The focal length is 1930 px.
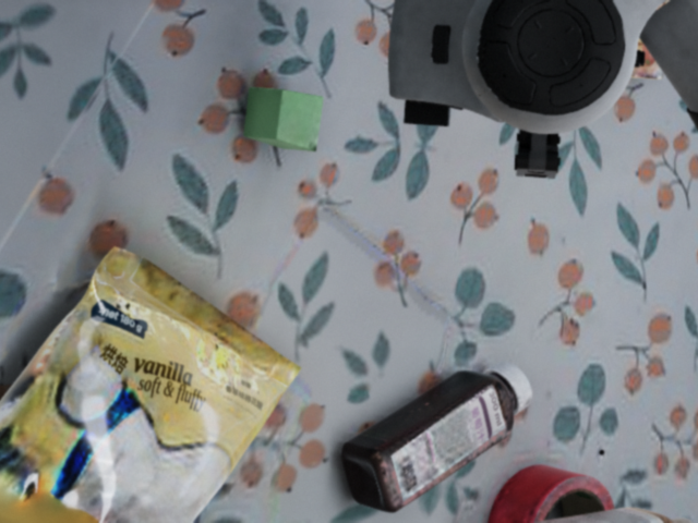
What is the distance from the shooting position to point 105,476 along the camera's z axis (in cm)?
119.1

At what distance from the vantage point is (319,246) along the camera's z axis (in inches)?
53.74

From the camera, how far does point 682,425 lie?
1.65 m

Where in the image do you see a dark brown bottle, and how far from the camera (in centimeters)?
(378, 479), 136.9 centimeters

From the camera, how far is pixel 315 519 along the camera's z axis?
1391 millimetres

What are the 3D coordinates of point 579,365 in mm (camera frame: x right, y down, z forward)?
(186, 84, 1555)

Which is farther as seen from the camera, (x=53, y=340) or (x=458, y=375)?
(x=458, y=375)

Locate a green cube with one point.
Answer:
(295, 125)

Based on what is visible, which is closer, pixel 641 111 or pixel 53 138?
pixel 53 138

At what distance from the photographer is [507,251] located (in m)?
1.49

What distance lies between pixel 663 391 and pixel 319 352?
383mm

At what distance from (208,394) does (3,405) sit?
5.67 inches

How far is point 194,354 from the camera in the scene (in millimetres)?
1262

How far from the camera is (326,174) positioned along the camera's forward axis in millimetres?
1362

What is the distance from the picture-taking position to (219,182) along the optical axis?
1.30 meters

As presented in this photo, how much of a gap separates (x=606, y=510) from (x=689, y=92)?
61.3 centimetres

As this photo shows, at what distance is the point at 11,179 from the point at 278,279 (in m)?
0.23

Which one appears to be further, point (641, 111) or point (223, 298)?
point (641, 111)

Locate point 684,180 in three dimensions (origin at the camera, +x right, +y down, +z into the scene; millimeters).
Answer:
(280, -68, 1613)
